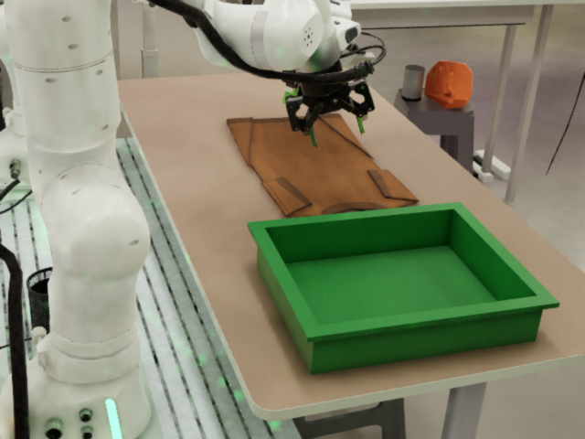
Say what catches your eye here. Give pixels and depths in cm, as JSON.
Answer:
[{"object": "tub", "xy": [366, 314], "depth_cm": 125.4}]

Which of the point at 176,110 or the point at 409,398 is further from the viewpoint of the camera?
the point at 409,398

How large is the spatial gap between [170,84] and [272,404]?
115.1cm

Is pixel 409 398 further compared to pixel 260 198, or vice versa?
pixel 409 398

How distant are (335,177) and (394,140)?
0.808 feet

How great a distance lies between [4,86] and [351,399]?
2499 millimetres

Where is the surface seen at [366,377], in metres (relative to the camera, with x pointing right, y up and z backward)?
(0.096, -0.207, -1.135)

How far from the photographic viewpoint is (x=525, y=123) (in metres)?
3.408

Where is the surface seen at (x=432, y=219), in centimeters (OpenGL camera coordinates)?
(22.8, -0.1, -140.9)

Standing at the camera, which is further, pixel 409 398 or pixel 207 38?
pixel 409 398

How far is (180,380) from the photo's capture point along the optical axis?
131.8cm

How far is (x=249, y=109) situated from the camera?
76.48 inches

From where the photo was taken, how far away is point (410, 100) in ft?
10.657

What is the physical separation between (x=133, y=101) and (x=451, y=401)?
3.391 feet

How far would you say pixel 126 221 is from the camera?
3.147ft

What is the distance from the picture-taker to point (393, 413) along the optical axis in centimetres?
221.2

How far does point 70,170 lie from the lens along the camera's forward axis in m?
1.025

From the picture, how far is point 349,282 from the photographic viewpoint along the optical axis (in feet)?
4.355
